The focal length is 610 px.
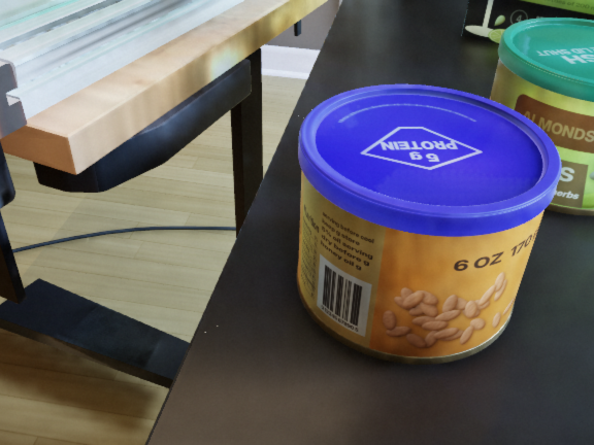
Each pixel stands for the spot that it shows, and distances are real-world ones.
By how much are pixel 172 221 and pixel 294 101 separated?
2.384 ft

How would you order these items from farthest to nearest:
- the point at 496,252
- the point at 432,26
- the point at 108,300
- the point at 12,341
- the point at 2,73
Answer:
the point at 108,300, the point at 12,341, the point at 432,26, the point at 2,73, the point at 496,252

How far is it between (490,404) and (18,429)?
3.325 feet

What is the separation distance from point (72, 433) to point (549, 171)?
1008 mm

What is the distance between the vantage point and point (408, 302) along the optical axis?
19.2 centimetres

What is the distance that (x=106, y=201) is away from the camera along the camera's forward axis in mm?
1536

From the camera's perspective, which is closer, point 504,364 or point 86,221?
point 504,364

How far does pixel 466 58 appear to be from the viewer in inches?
17.03

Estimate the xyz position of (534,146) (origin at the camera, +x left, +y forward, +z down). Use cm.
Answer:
(-8.1, 20.6, -2.6)

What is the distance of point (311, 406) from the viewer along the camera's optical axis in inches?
7.70

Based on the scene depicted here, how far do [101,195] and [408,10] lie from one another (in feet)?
3.93

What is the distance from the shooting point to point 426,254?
18.0 centimetres

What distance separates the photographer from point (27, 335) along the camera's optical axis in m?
1.08

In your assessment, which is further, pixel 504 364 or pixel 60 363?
pixel 60 363

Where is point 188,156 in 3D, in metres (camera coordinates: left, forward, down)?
(0.300, 1.719, -0.184)

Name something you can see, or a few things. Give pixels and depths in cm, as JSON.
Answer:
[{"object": "can", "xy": [388, 287], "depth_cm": 19.1}]

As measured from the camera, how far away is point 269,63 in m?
2.16

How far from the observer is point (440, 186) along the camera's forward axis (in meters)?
0.18
